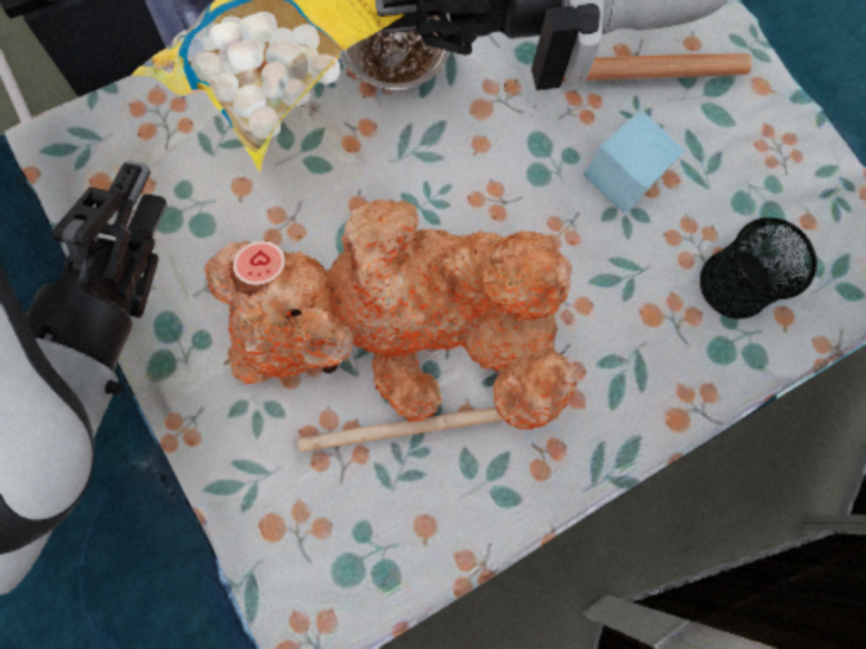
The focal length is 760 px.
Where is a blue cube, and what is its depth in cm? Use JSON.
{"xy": [633, 159], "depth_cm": 84.6}
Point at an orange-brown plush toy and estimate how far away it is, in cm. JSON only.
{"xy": [447, 291], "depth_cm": 74.9}
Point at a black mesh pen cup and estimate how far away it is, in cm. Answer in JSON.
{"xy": [751, 291], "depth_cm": 80.4}
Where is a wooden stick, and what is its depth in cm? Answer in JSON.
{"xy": [450, 421], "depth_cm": 81.1}
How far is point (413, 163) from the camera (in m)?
0.902
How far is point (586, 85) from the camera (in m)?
0.946
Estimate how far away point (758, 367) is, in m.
0.867
